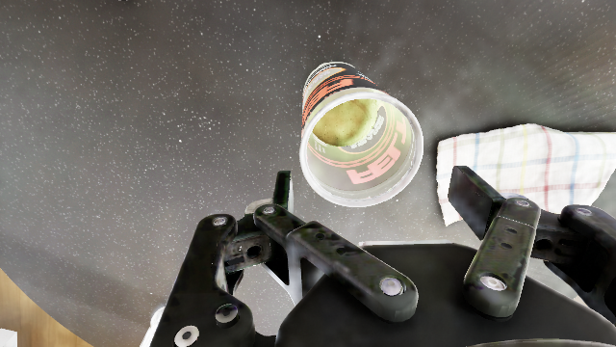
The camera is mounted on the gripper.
how far is it the clear tube at pixel x=342, y=177 to the surface at x=178, y=40
Answer in m. A rough figure will do. Answer: 0.27
Where along the depth axis is the surface at x=567, y=134, counting from the camera? Answer in m. A rough figure will do. Answer: 0.39
Which of the surface at x=115, y=337 and the clear tube at pixel x=342, y=177 is at the greater distance from the camera? Answer: surface at x=115, y=337
Would you say the surface at x=178, y=40 is behind the surface at x=96, y=330, depth-wise, from the camera's view? Answer: No.
Which object, the surface at x=183, y=15 or the surface at x=499, y=237, has more distance to the camera? Answer: surface at x=183, y=15
Based on this photo, what's the distance between the surface at x=499, y=237 and the surface at x=272, y=80? Answer in m. A rough figure will do. Answer: 0.33
How much is the distance from the surface at x=96, y=330 to the surface at x=183, y=15? Answer in m. A rough figure will do. Answer: 0.60
